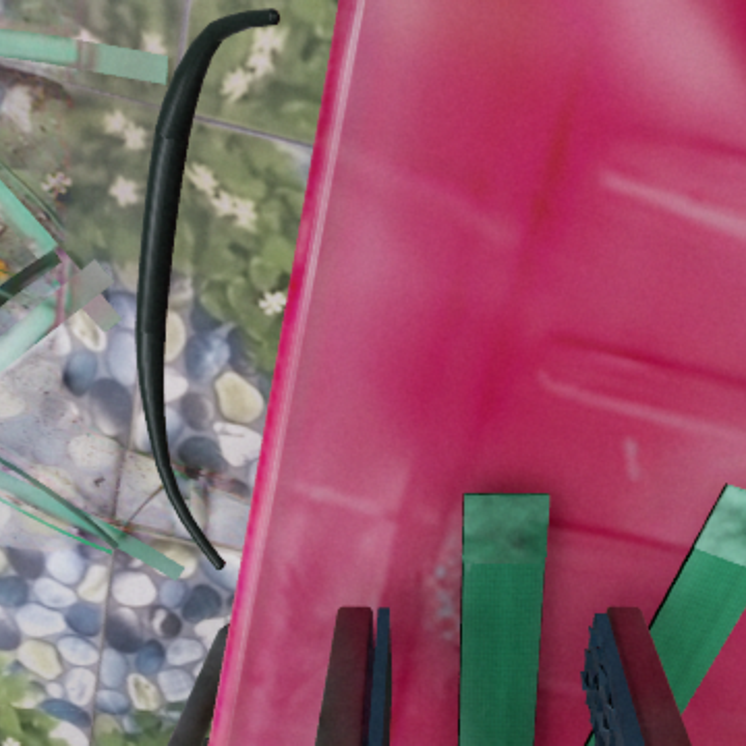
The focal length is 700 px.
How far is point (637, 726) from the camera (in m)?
0.102
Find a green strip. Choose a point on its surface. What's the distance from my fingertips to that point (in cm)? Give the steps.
Where the fingertips would meet: at (487, 646), depth ≈ 12.5 cm
Green strip: at (492, 533), depth ≈ 12.8 cm
Ahead = object depth - fingertip depth = 12.8 - 12.5 = 0.3 cm
Right of the fingertips ≈ 0.1 cm
Down from the fingertips ≈ -1.9 cm
Distance = √(ahead² + right² + down²) = √(0.3² + 0.1² + (-1.9)²) = 1.9 cm
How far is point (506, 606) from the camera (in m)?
0.134
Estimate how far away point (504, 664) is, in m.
0.138
